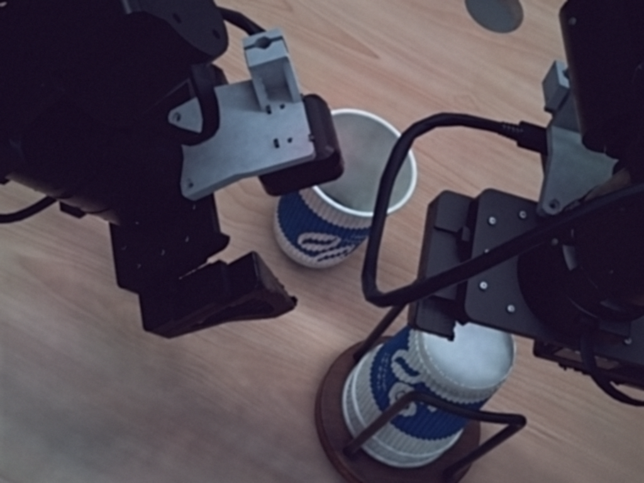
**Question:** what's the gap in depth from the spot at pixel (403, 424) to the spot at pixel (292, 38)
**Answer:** 0.185 meters.

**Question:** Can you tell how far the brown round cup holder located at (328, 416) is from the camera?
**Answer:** 0.778 meters.

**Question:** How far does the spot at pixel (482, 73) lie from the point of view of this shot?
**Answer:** 0.962 meters.

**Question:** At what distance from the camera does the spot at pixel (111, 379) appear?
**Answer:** 0.759 meters.

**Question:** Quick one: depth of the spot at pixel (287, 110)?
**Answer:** 0.616 meters.

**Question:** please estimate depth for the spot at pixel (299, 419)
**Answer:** 0.786 meters.

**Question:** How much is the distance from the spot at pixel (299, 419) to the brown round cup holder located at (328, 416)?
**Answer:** 0.020 meters.

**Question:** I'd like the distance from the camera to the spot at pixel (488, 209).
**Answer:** 0.589 meters.

